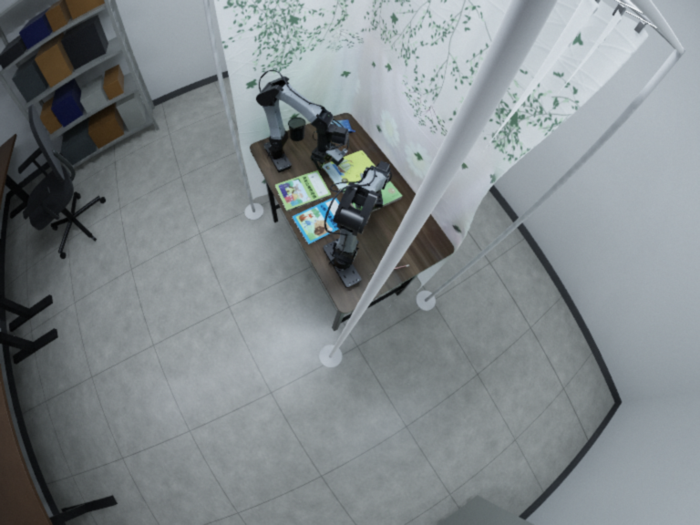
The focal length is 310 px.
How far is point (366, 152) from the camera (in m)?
1.50
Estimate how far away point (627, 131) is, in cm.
115.4
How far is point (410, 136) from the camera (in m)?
1.17
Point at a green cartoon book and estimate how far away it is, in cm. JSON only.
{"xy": [303, 191], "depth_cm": 134.8}
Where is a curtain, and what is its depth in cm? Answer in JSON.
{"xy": [586, 10], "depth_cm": 21.0}
